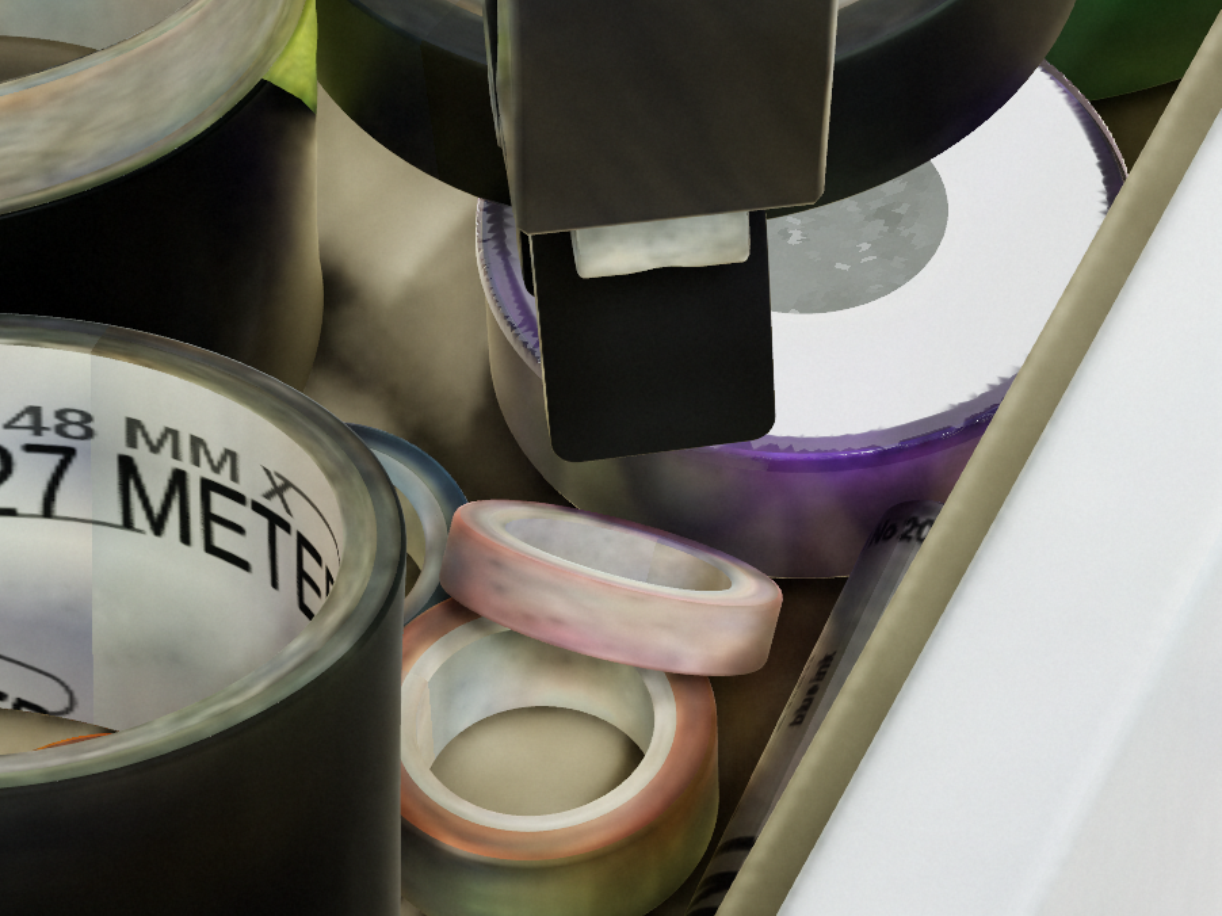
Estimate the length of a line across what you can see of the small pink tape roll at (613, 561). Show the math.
True size ≈ 3.5 cm
Edges: (445, 547), (774, 629)
Size in the image = √((774 − 445)² + (629 − 547)²) = 339 px
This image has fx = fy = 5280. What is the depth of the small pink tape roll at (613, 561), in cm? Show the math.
Depth = focal length × true size ÷ size in the image = 5280 × 3.5 ÷ 339 = 54.5 cm
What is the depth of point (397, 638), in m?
0.505
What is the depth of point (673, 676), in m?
0.549
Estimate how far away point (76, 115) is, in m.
0.539
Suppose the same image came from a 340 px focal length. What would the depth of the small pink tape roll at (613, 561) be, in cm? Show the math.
Depth = focal length × true size ÷ size in the image = 340 × 3.5 ÷ 339 = 3.5 cm
